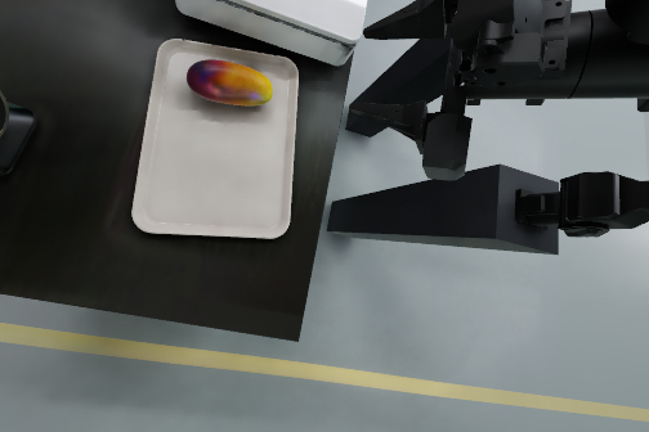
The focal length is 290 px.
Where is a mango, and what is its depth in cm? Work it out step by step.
Pixel: (238, 90)
Opposite edges: (186, 74), (272, 91)
Size in pixels = √((272 - 186)² + (91 - 74)²) = 88 px
Actual size ≈ 13.0 cm
Depth = focal length × actual size / size in pixels = 290 × 13.0 / 88 = 42.8 cm
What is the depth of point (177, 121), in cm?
46.2
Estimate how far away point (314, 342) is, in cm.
123.0
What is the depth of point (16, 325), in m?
1.01
